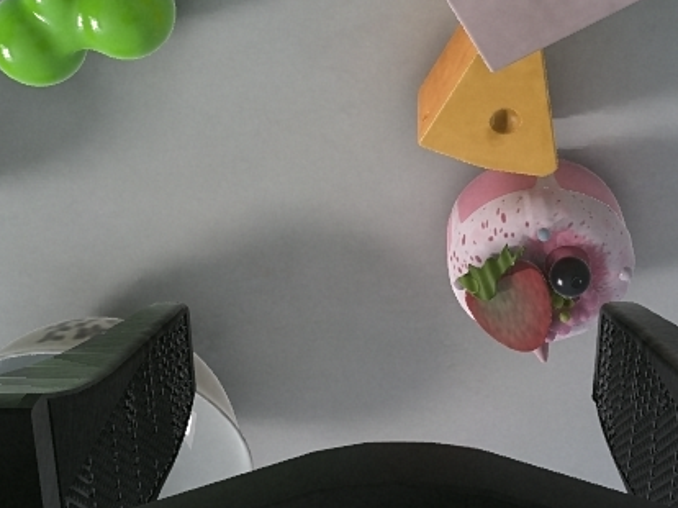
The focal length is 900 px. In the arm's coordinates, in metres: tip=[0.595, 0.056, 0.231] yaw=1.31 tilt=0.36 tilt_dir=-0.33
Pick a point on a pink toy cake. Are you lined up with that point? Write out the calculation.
Pink toy cake: at (523, 282)
Where the gripper would land: (403, 11)
Error right in the image: about 0.042 m
Error up in the image: about -0.078 m
Image right, in the arm's axes = (cos(yaw), sin(yaw)) = (cos(1.31), sin(1.31)) = (0.258, 0.966)
Image up, in the arm's axes = (-sin(yaw), cos(yaw)) = (-0.966, 0.258)
Move = error right * image right + error up * image up = 0.042 * (0.258, 0.966) + (-0.078) * (-0.966, 0.258) = (0.086, 0.020) m
Goal = tip + move = (0.595, 0.056) + (0.086, 0.020) = (0.681, 0.076) m
Distance to move = sqrt(0.086^2 + 0.020^2) = 0.088 m
Lined up (within 0.02 m)? 0.088 >= 0.02, so no
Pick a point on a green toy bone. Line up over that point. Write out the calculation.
Green toy bone: at (138, 22)
Where the gripper would land: (403, 11)
Error right in the image: about -0.079 m
Error up in the image: about 0.009 m
Image right, in the arm's axes = (cos(yaw), sin(yaw)) = (cos(1.31), sin(1.31)) = (0.258, 0.966)
Image up, in the arm's axes = (-sin(yaw), cos(yaw)) = (-0.966, 0.258)
Move = error right * image right + error up * image up = -0.079 * (0.258, 0.966) + 0.009 * (-0.966, 0.258) = (-0.029, -0.074) m
Goal = tip + move = (0.595, 0.056) + (-0.029, -0.074) = (0.566, -0.018) m
Distance to move = sqrt((-0.029)^2 + (-0.074)^2) = 0.079 m
Lined up already (within 0.02 m)? 0.079 >= 0.02, so no
